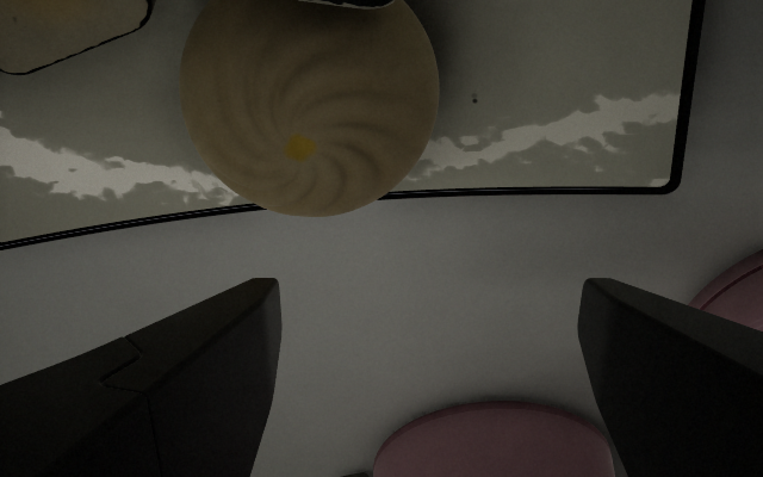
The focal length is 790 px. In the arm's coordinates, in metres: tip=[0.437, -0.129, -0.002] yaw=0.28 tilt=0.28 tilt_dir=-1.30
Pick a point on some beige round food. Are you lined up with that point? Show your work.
Beige round food: at (354, 97)
Spot straight below the gripper: (416, 67)
Gap right in the picture ≈ -0.013 m
Gap up in the picture ≈ 0.001 m
Picture right, in the arm's axes = (cos(yaw), sin(yaw)) = (cos(0.28), sin(0.28)) = (0.961, 0.276)
Picture up, in the arm's axes = (-sin(yaw), cos(yaw)) = (-0.276, 0.961)
Move = gap right · picture right + gap up · picture up = -0.013 · (0.961, 0.276) + 0.001 · (-0.276, 0.961) = (-0.013, -0.003) m
New position = tip + move = (0.437, -0.129) + (-0.013, -0.003) = (0.424, -0.132) m
Distance to move = √((-0.013)² + (-0.003)²) = 0.013 m
Lined up (within 0.02 m)? 0.013 < 0.02, so yes
